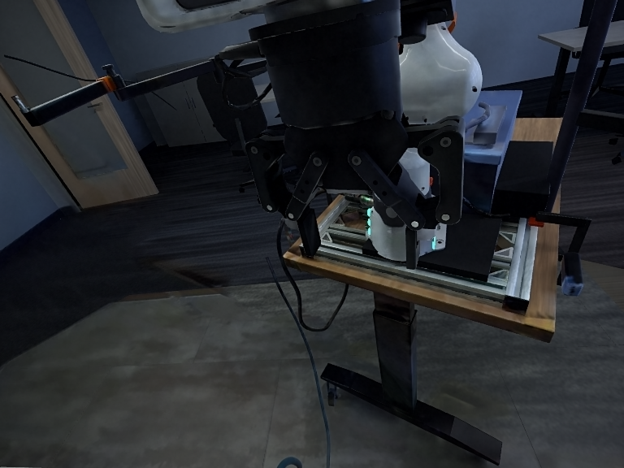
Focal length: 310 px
Give me the range from the camera to pixel x=314, y=302.
[a] 174.3 cm
[b] 253.8 cm
[c] 369.5 cm
[d] 537.9 cm
-> [a] 174.3 cm
Is pixel x=405, y=220 farther from the camera than pixel x=458, y=45, or is it the other way around?
[a] pixel x=405, y=220
[b] pixel x=458, y=45
-> [b] pixel x=458, y=45
Tell me the distance from the viewpoint to pixel x=435, y=262.
[a] 64.8 cm
[b] 132.1 cm
-> [a] 64.8 cm
What is the true 3D distance from pixel x=469, y=348 to pixel x=458, y=45?
[a] 88.2 cm
[b] 127.3 cm
[c] 183.9 cm
[d] 265.6 cm
-> [b] 127.3 cm
Can you tell how far pixel x=469, y=348 is from the camera?
[a] 280.0 cm
[b] 31.9 cm
[c] 135.8 cm
[d] 65.8 cm
-> [c] 135.8 cm
Find how much deeper pixel x=191, y=432 is than pixel x=418, y=47 in this image.
[a] 22.0 cm
[b] 82.5 cm
[c] 159.6 cm
[d] 42.6 cm
-> [b] 82.5 cm
Pixel x=405, y=220 from pixel x=314, y=302, distance?
[a] 410.0 cm
[b] 658.2 cm
[c] 255.4 cm
[d] 159.1 cm
-> [d] 159.1 cm
